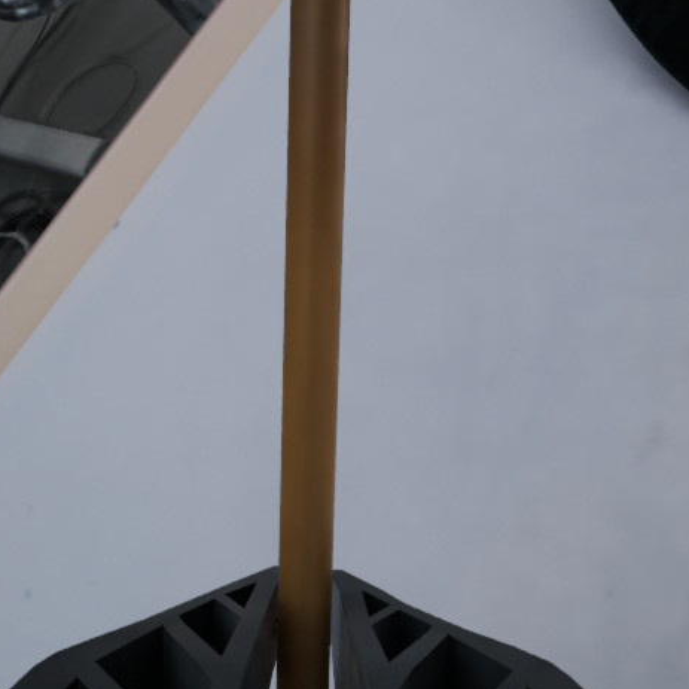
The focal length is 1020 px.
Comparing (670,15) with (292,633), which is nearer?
(292,633)

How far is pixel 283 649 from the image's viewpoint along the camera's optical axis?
10.2 centimetres

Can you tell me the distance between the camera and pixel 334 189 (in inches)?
3.59

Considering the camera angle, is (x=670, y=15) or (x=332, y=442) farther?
(x=670, y=15)

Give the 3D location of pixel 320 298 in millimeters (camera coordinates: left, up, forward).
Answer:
(2, 4, 93)

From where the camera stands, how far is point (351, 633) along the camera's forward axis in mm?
92

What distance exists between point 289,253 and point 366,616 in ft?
0.114

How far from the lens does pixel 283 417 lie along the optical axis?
0.320 feet

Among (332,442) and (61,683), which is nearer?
(61,683)

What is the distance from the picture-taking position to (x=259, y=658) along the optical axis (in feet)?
0.297

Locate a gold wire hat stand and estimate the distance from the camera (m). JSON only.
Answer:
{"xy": [310, 371], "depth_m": 0.095}

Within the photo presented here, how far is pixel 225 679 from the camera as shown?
0.079 meters

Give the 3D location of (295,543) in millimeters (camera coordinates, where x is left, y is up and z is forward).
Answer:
(5, -19, 99)

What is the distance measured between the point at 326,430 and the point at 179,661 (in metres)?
0.024

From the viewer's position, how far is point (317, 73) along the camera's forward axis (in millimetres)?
88

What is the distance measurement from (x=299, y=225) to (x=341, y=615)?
39 mm

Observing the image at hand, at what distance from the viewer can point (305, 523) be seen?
0.322ft
